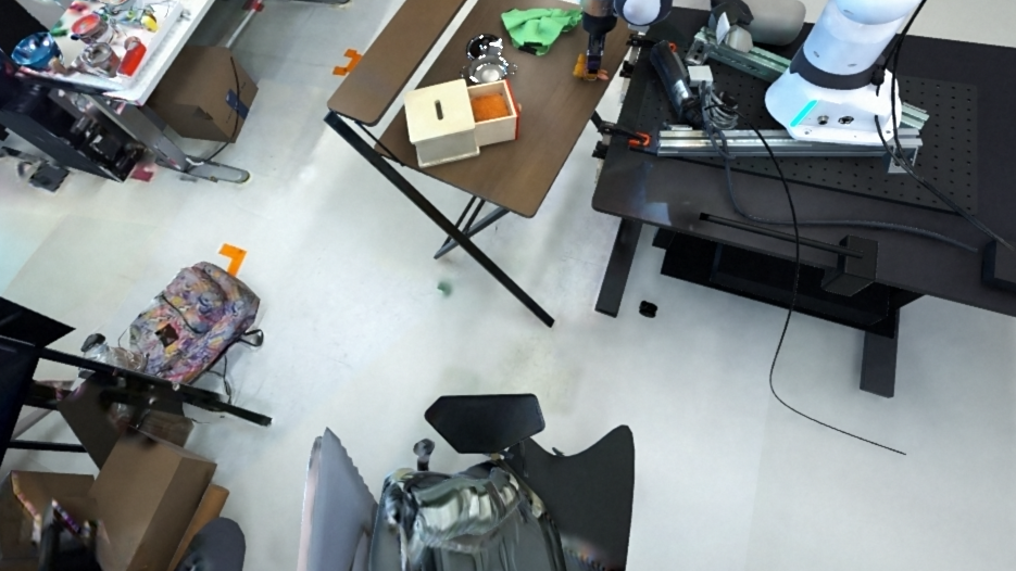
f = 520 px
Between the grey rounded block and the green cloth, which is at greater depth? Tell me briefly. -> The green cloth, it's more distant.
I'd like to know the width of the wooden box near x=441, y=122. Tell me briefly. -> roughly 7.1 in
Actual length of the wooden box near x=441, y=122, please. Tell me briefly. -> It's 10.8 in long.
